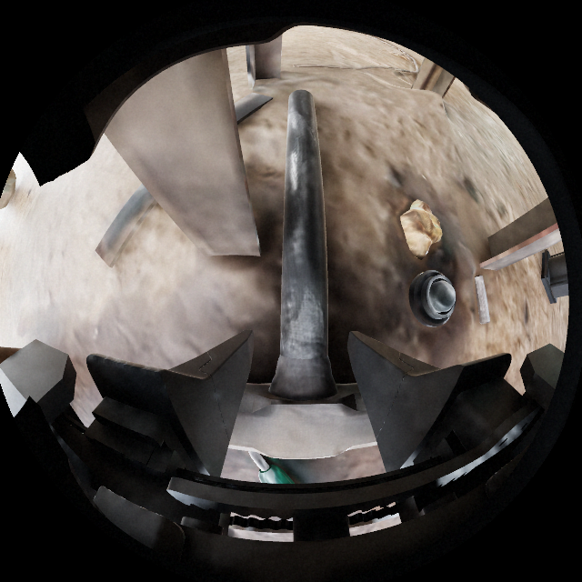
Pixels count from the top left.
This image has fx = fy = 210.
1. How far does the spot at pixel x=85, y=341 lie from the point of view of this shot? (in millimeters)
123
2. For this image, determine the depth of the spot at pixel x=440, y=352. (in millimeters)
130
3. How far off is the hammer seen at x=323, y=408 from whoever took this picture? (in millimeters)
90
